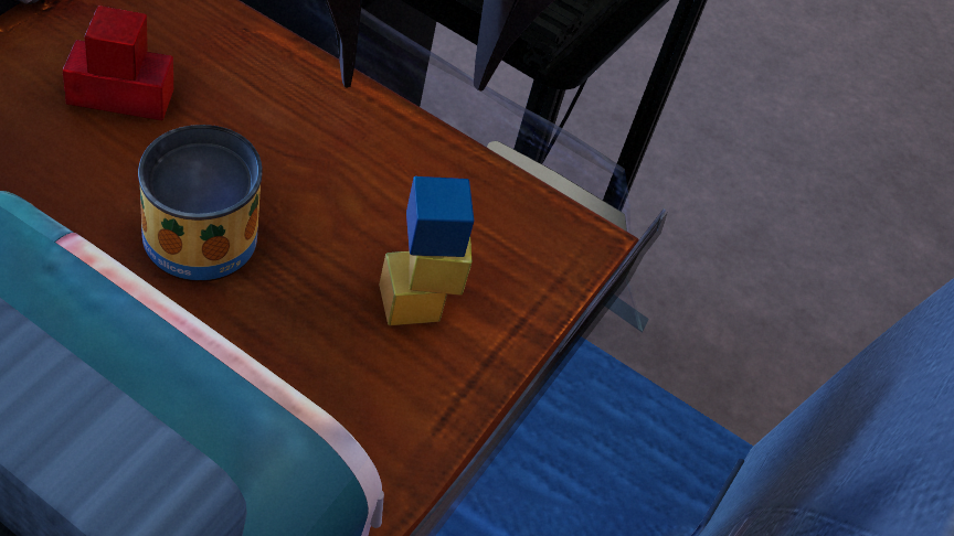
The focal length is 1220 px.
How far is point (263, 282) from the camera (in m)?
0.675
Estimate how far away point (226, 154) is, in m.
0.669
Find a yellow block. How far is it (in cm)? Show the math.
Location: (451, 279)
Edges: (409, 266), (470, 266)
Span in the image = 470 - 409 = 61 px
Real span ≈ 3.3 cm
Distance from the camera = focal length × real span / span in the image = 1220 × 3.3 / 61 = 66.0 cm
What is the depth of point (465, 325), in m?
0.670
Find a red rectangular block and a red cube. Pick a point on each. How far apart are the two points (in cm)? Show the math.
Red rectangular block: at (152, 84), depth ≈ 72.7 cm
Red cube: at (124, 57), depth ≈ 71.3 cm
Offset in the image plane ≈ 2.0 cm
Depth offset = 72.7 - 71.3 = 1.4 cm
Distance = √(offset in the image plane² + depth offset²) = √(2.0² + 1.4²) = 2.4 cm
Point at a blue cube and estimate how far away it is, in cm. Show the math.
Location: (445, 235)
Edges: (439, 255), (441, 177)
Span in the image = √((441 - 439)² + (255 - 177)²) = 78 px
Real span ≈ 4.0 cm
Distance from the camera = focal length × real span / span in the image = 1220 × 4.0 / 78 = 62.6 cm
